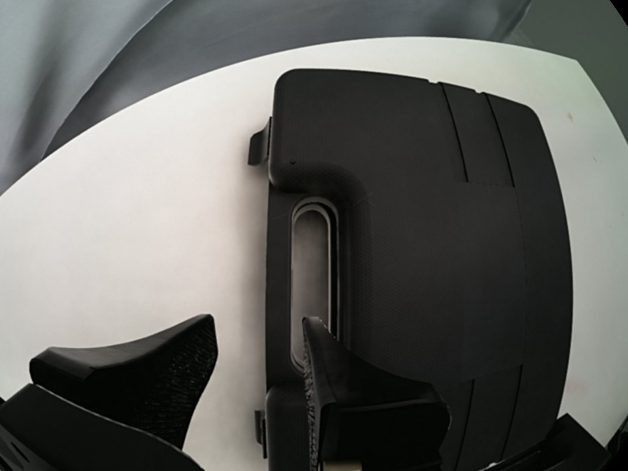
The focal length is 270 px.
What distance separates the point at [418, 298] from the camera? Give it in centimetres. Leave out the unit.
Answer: 12.0
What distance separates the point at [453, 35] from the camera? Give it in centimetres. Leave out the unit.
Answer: 55.3
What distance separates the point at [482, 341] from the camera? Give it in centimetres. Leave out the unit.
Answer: 11.6
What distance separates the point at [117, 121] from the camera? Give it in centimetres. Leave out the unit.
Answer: 19.7
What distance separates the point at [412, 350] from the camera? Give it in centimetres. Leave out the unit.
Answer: 11.5
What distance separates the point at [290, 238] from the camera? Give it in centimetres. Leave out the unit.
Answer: 13.9
